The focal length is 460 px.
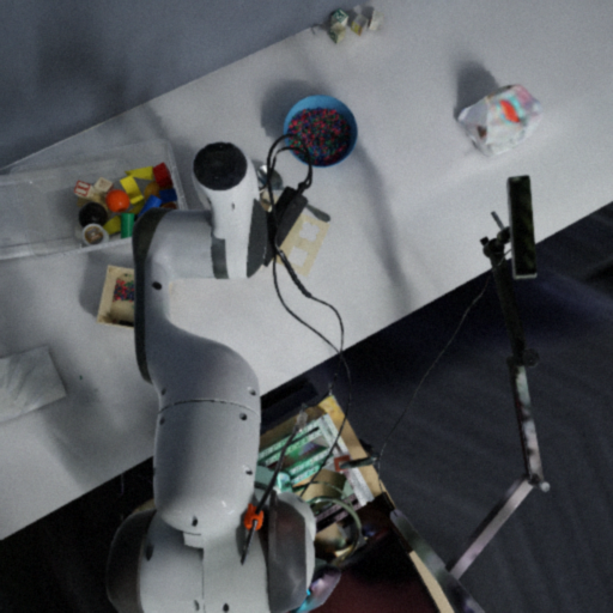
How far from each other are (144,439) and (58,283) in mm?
414

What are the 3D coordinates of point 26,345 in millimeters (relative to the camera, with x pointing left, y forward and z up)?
(636, 1047, -89)

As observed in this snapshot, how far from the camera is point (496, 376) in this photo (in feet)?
7.24

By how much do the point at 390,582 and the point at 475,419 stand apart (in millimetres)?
1258

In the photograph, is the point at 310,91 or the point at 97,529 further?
the point at 97,529

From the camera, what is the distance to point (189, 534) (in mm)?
448

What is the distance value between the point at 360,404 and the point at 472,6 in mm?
1565

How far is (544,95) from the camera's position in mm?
1212

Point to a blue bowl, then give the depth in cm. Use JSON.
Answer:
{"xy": [322, 98], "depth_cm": 109.2}

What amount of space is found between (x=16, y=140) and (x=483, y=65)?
1.16 m

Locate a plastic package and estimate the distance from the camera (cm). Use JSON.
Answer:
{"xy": [495, 125], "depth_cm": 110.9}

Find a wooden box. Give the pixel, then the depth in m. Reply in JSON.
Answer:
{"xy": [107, 314], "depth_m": 1.051}

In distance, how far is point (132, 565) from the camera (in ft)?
1.49

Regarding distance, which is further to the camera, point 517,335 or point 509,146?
point 509,146

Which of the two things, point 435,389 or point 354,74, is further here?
point 435,389

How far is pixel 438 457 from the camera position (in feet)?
7.03

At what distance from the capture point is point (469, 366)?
2201 mm

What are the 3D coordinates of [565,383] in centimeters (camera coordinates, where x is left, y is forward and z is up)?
(-125.5, 222.8, -37.4)

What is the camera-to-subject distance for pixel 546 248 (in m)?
2.29

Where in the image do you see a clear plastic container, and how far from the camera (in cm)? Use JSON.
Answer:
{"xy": [53, 216], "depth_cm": 106.0}

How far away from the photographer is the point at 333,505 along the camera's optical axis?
1.14 m
